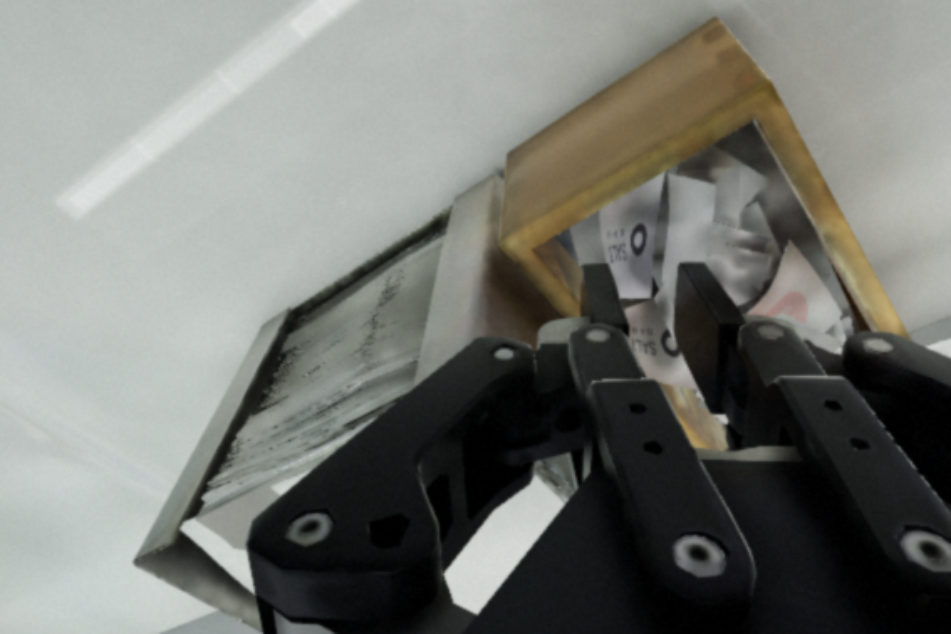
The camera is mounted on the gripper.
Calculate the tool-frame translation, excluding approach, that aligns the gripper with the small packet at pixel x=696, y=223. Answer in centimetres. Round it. Go 2 centimetres right and 1 centimetre up.
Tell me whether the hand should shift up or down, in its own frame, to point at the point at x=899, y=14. Shift up.
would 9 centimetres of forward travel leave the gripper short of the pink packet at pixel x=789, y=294 No
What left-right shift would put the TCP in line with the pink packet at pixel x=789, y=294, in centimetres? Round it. 6 centimetres right.
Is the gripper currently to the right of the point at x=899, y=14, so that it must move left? No
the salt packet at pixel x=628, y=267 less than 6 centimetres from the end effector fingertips Yes
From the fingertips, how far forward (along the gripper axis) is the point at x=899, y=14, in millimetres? Close to 71 millimetres.
